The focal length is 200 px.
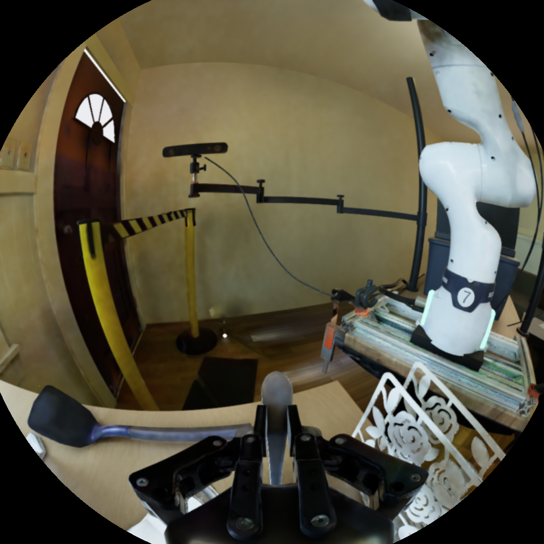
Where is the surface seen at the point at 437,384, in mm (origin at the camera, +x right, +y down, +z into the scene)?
(123, 83, 100)

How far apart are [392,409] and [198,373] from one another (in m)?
1.351

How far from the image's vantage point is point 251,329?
1.749 meters

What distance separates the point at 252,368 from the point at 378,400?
840 millimetres

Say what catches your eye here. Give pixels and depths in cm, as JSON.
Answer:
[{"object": "white napkin holder", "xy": [428, 425], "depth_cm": 7.2}, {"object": "spatula", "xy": [150, 434], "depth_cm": 15.8}]

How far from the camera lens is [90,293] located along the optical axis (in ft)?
2.835

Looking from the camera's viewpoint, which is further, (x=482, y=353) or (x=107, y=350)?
(x=107, y=350)

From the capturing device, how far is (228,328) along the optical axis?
1.755 meters

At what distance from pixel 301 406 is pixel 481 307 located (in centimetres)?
35.1

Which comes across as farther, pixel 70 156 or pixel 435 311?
pixel 70 156

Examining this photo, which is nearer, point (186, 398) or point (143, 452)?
point (143, 452)

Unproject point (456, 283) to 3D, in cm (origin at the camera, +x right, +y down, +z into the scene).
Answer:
(32.1, 2.1, 25.4)

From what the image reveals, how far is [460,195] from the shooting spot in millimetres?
218

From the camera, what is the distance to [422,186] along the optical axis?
21.90 inches

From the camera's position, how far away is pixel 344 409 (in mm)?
238

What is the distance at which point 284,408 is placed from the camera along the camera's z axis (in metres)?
0.131

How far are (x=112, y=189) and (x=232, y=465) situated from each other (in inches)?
67.75

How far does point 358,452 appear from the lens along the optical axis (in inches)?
2.62
